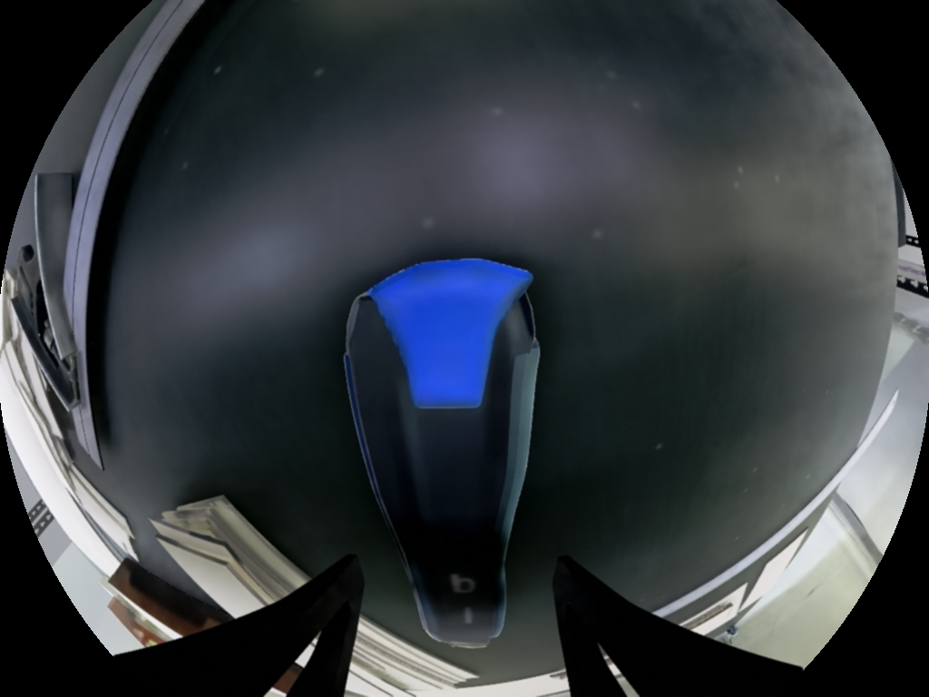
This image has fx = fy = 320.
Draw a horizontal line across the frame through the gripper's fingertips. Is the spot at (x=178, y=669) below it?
Yes.
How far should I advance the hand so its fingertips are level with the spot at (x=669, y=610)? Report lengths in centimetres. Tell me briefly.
Looks like 3.6 cm.
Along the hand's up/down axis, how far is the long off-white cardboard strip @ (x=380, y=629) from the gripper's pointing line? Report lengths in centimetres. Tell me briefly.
Nudge it 9.5 cm down.
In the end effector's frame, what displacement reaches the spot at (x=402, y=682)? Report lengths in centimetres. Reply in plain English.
To get to the spot at (x=402, y=682): 4.8 cm to the left, 20.9 cm down and 4.0 cm forward.
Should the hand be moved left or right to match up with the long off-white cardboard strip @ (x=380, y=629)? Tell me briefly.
The long off-white cardboard strip @ (x=380, y=629)? left.
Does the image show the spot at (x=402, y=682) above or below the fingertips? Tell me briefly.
The spot at (x=402, y=682) appears below the fingertips in the image.
